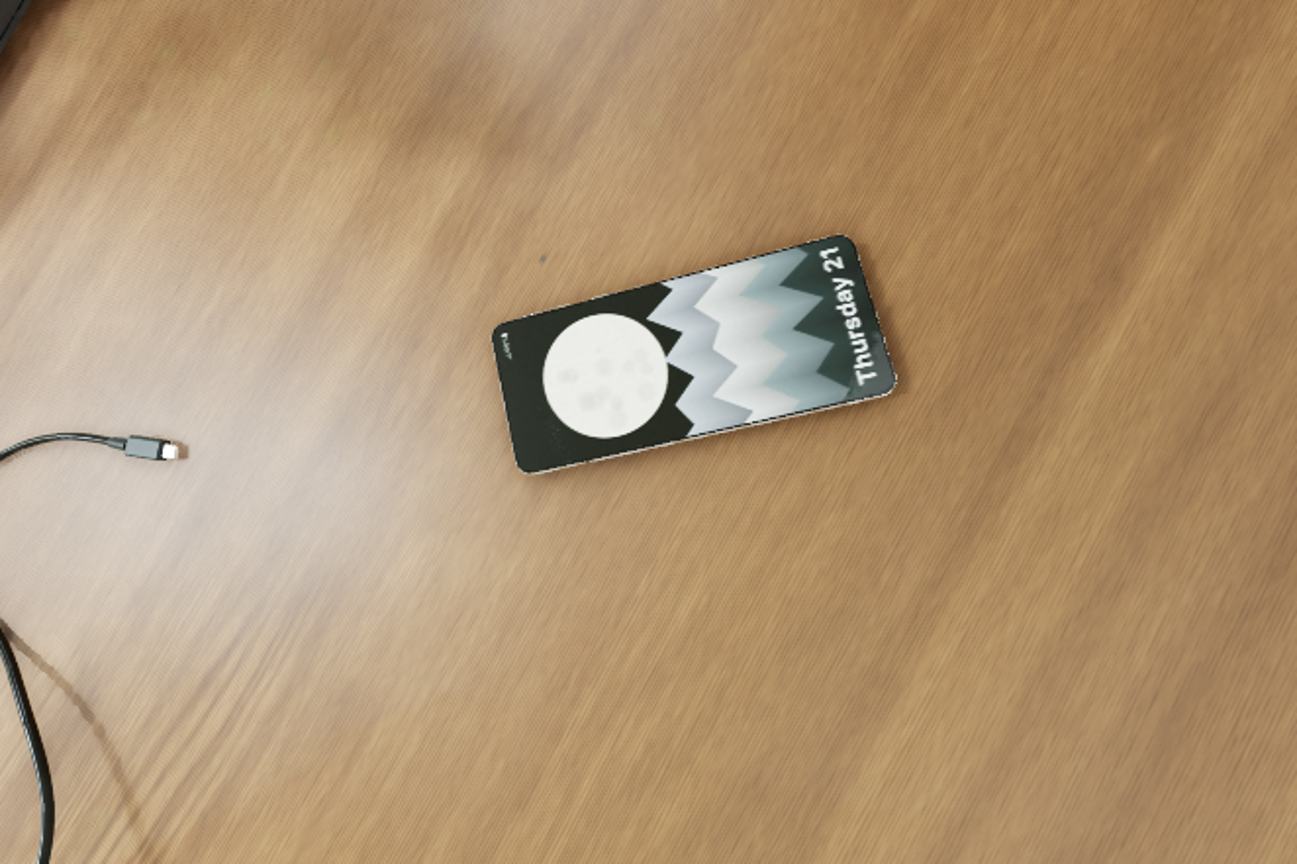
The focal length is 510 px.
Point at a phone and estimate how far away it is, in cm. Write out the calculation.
Location: (733, 341)
Edge pixels: (501, 396), (875, 312)
Span in the image = sqrt((875 - 501)**2 + (396 - 312)**2) = 383 px
Actual span ~ 16.4 cm
Depth = focal length * actual span / span in the image = 510 * 16.4 / 383 = 21.8 cm
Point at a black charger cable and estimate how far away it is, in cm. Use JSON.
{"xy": [42, 768], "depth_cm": 23.2}
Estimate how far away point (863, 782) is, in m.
0.199
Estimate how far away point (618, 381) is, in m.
0.224
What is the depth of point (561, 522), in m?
0.228
